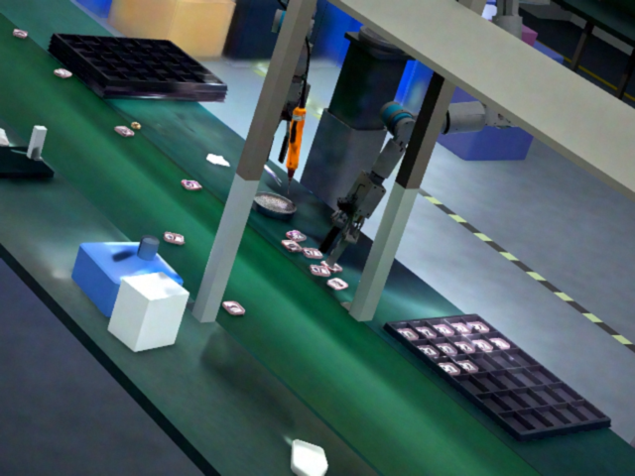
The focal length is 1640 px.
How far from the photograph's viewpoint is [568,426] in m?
3.528

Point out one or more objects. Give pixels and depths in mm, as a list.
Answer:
- black tray (185,95): 4677 mm
- black rectangular slab (19,165): 3892 mm
- round silver mesh tray (275,209): 4140 mm
- dark compartment tray (520,412): 3533 mm

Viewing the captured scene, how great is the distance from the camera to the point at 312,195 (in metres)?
4.331

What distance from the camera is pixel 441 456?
327.4cm

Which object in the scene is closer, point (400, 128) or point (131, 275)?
point (131, 275)

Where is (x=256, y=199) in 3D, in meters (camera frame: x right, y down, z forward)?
(-0.155, -0.097, 4.162)

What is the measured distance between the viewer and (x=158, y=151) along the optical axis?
4.283 meters

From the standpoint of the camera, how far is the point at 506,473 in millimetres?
3293

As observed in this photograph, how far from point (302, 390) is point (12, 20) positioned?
2.000 metres

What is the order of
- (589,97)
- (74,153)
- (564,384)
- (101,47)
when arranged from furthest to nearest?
(101,47), (74,153), (564,384), (589,97)

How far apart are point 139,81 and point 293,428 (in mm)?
1646

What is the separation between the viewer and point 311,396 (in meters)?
3.336

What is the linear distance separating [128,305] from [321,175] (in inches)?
50.48

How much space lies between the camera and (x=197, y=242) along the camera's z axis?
390.5 cm

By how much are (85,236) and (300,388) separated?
66.8 cm

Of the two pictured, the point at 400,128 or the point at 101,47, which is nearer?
the point at 400,128

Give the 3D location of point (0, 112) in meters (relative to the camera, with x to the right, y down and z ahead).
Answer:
(-0.813, -0.322, 4.193)

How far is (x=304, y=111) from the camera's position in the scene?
4110 millimetres
